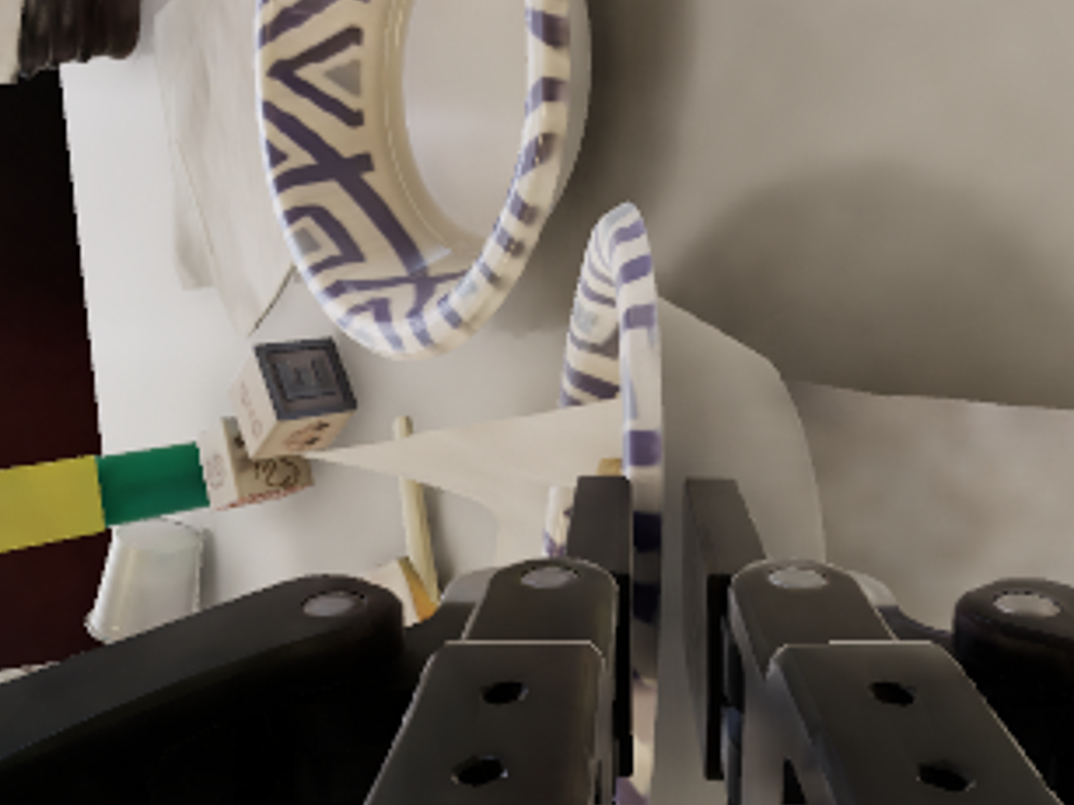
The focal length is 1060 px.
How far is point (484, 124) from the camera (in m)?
0.300
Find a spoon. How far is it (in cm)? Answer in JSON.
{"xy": [421, 554], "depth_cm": 33.7}
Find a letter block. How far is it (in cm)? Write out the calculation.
Position in the image: (271, 404)
Edge pixels: (235, 414), (346, 377)
Span in the image = √((346 − 235)² + (414 − 377)²) = 117 px
Real span ≈ 4.1 cm
Depth = focal length × real span / span in the image = 1060 × 4.1 / 117 = 37.1 cm
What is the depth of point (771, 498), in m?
0.157
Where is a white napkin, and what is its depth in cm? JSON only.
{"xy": [194, 267], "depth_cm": 46.6}
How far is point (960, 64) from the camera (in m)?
0.192
